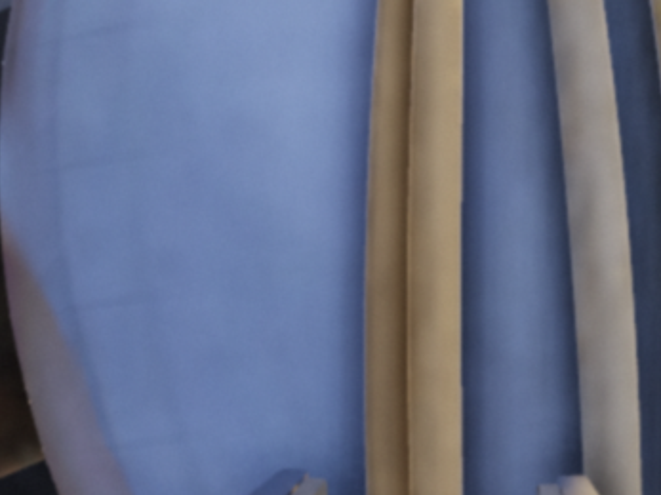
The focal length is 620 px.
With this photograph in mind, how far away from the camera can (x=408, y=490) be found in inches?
3.75

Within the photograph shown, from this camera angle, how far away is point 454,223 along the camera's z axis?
0.298ft

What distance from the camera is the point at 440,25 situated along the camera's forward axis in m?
0.090

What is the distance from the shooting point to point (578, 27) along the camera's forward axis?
0.087 metres

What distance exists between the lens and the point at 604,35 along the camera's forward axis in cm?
8.7

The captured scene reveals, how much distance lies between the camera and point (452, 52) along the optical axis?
91 millimetres

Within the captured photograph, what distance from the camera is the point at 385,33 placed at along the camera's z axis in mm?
97

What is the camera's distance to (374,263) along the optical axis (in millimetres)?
96

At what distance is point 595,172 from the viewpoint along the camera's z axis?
86 millimetres
